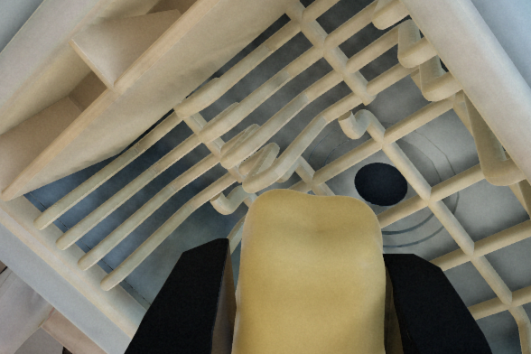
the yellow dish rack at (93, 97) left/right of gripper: Left.
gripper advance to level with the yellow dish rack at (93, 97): 5 cm.
